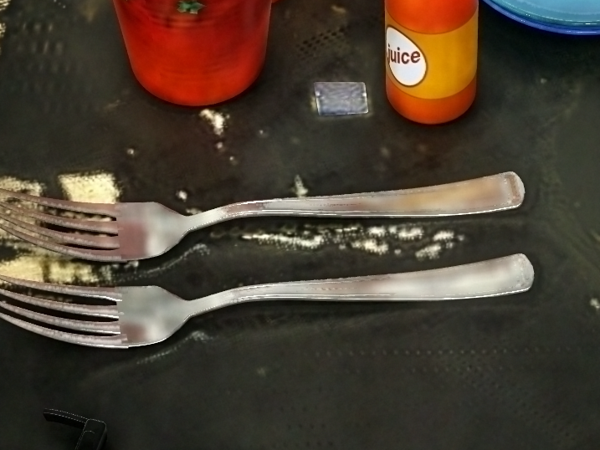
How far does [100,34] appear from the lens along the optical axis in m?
1.152

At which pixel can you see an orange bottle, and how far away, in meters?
[446,68], 1.095 meters

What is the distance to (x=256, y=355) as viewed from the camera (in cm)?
106.2

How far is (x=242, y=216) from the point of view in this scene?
108.8 centimetres

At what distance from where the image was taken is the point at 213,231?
1.095 meters

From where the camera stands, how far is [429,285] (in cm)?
107.7

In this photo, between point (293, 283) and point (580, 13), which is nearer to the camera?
point (293, 283)

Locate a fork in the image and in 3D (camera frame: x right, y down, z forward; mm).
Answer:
(166, 314), at (-46, 31, 1070)

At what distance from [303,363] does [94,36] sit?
16.7cm

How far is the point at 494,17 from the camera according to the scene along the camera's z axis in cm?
115.2

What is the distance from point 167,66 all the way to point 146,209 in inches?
2.06

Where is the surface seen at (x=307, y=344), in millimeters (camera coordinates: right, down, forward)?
(3, 41, 1064)

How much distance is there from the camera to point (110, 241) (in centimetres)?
108.9

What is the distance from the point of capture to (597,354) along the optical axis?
1.058m

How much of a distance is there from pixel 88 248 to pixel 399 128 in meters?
0.122

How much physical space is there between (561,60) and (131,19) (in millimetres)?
161

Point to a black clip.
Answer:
(92, 445)

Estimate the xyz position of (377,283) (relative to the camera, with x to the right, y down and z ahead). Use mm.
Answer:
(27, 20, 1075)
